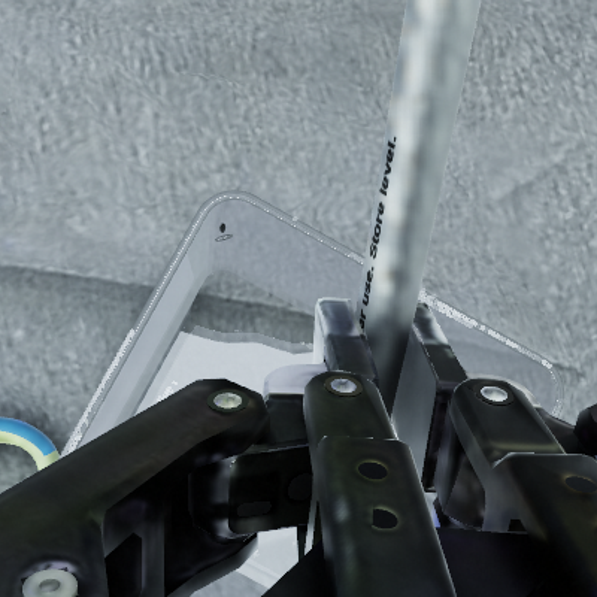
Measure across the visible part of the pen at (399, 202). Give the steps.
True span ≈ 1.1 cm
Endpoints: (374, 197), (437, 210)
Span in pixels = √((437 - 374)² + (210 - 197)²) = 64 px
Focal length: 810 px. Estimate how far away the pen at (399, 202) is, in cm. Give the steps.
Distance = focal length · true span / span in pixels = 810 · 1.1 / 64 = 13.9 cm
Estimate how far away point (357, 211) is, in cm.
27.4
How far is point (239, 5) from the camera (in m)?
0.277
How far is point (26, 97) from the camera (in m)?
0.266
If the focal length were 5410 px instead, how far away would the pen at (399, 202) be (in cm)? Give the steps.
Distance = focal length · true span / span in pixels = 5410 · 1.1 / 64 = 93.0 cm
